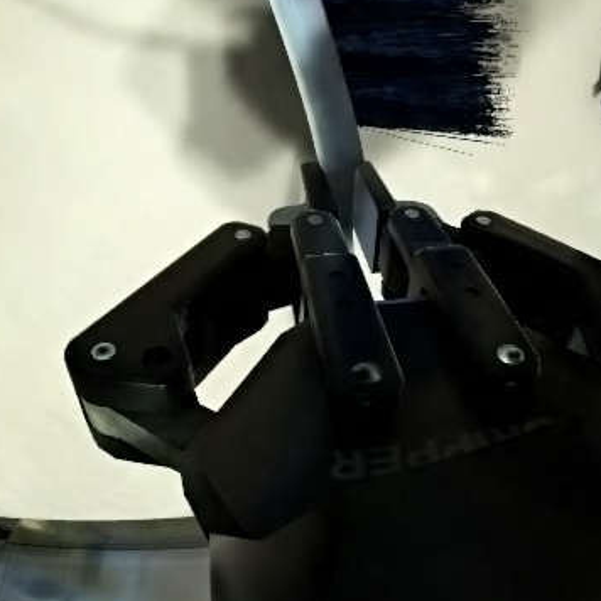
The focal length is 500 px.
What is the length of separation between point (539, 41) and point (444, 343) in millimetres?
199

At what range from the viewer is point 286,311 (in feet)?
0.955

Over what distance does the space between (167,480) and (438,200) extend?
302 millimetres

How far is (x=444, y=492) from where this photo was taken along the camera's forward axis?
4.5cm

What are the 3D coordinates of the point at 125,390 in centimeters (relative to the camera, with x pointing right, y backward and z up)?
(-2.9, -8.2, -1.6)

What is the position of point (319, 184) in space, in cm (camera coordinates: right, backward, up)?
(0.6, -14.6, 3.4)

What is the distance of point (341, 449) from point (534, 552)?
0.039 m

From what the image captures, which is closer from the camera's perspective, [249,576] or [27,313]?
[249,576]

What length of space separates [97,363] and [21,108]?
7.32 inches

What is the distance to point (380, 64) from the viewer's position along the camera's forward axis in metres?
0.127

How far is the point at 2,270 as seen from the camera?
259 mm

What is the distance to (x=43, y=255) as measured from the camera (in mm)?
255

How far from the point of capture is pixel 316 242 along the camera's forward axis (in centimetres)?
11.6

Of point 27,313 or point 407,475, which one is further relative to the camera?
point 27,313

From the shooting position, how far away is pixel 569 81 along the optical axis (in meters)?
0.223

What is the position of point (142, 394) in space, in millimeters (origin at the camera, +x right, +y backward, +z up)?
(-26, -82, -17)

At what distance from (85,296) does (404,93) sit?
0.715ft

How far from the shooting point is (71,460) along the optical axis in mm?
372

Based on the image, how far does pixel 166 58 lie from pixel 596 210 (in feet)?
0.863

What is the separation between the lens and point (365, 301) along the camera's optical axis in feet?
0.303
